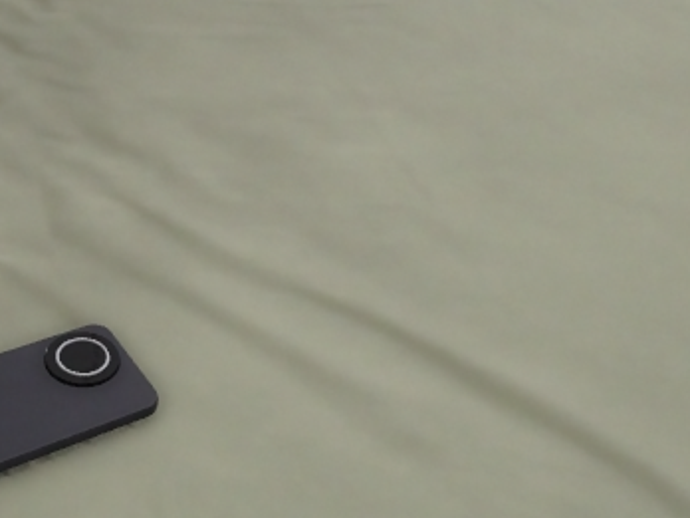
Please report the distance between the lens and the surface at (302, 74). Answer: Around 104.6 centimeters
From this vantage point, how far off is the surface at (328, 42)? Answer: Around 109.9 centimeters
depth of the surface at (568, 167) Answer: Around 100.4 centimeters
